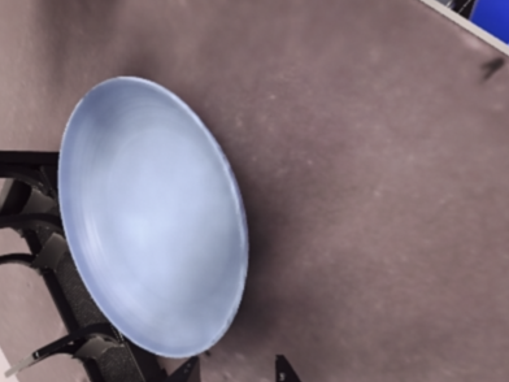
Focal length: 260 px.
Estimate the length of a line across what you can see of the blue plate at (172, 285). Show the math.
Actual size ≈ 19.5 cm
Opposite edges: (108, 79), (199, 353)
Size in pixels = √((199 − 108)² + (353 − 79)²) = 289 px
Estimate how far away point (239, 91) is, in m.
0.16
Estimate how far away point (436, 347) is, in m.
0.13
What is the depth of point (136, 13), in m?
0.18
